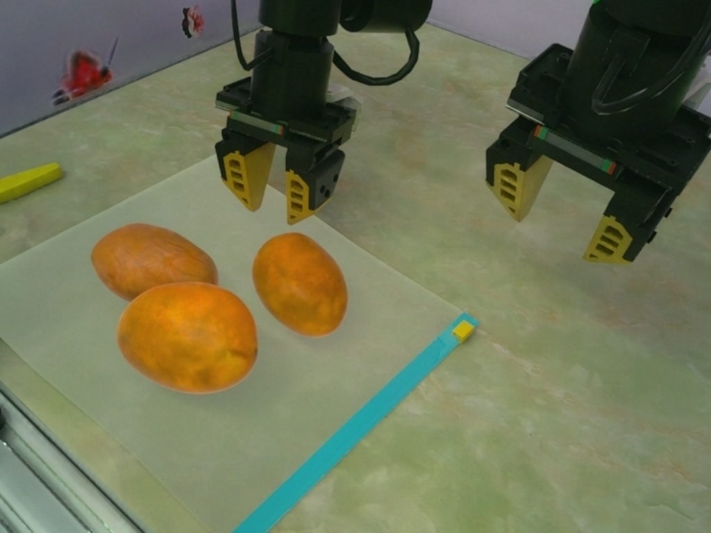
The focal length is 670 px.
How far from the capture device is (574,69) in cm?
32.2

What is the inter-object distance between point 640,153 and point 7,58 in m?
0.710

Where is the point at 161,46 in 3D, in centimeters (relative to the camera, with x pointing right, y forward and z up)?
(-26.5, 91.1, 30.0)

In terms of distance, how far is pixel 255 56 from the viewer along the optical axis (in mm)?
475

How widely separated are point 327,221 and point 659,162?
33.5cm

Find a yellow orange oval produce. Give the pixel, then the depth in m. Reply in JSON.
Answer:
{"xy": [171, 343], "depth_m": 0.411}

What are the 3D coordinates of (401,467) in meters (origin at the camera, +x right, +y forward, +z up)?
(0.030, 0.431, -0.130)

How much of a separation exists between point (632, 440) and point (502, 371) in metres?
0.097

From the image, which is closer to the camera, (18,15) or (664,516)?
(664,516)

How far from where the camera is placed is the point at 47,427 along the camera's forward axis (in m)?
0.440

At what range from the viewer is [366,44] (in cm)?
87.5

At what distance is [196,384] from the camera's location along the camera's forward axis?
16.58 inches

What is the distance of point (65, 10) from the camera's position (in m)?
0.782

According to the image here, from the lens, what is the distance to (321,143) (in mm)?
488

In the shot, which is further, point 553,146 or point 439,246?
point 439,246

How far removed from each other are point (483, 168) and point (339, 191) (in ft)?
0.502

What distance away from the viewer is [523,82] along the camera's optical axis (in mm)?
348

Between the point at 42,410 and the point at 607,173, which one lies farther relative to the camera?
the point at 42,410
